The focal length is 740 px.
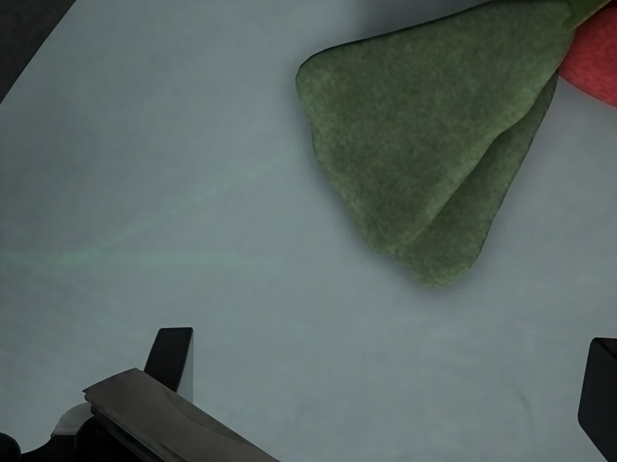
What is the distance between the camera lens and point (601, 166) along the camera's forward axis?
26.1cm

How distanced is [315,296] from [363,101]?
68 millimetres

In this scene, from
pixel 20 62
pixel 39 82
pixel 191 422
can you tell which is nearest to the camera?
pixel 191 422

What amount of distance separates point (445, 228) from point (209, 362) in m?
0.09

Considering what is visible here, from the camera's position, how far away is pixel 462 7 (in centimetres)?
26.1

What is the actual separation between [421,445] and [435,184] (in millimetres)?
91

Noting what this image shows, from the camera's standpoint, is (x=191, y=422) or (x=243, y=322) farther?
(x=243, y=322)

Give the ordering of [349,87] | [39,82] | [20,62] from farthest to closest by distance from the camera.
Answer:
[20,62], [39,82], [349,87]

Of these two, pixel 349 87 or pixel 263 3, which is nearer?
pixel 349 87

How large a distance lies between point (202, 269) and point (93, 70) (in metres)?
0.08

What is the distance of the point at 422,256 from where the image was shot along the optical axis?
241mm

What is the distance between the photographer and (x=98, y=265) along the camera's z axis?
0.820 ft

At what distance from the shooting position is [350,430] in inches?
9.93

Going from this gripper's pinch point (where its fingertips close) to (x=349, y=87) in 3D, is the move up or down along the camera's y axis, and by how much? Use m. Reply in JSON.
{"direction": "up", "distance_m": 0.071}

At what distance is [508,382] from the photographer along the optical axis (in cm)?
25.6

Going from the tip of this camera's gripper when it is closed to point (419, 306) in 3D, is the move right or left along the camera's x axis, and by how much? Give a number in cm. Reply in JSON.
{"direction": "right", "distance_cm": 2.1}

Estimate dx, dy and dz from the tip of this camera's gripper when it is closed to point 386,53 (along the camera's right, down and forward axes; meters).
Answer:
(0.006, -0.080, 0.051)

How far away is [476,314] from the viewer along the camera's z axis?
0.842ft

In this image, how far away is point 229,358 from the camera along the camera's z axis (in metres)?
0.25

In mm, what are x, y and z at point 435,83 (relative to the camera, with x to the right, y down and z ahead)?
(37, -44, 220)

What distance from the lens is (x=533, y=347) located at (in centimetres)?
25.7

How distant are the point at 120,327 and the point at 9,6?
875 millimetres

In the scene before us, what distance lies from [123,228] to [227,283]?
0.130ft

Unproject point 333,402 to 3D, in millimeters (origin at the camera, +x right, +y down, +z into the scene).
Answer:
(9, 58, 252)

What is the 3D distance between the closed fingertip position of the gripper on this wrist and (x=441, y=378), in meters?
0.09

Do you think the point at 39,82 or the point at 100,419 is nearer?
the point at 100,419

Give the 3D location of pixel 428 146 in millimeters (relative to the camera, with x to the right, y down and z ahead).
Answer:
(37, -26, 227)
